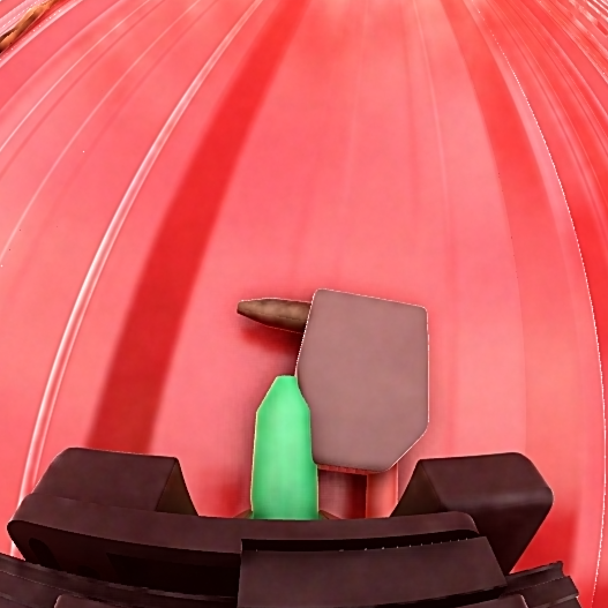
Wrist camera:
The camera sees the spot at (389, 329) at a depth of 6.9 inches.
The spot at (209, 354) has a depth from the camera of 7.5 inches.
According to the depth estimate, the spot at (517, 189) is 10.3 inches from the camera.
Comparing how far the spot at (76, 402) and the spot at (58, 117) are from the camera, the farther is the spot at (58, 117).
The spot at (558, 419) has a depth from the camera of 7.0 inches.
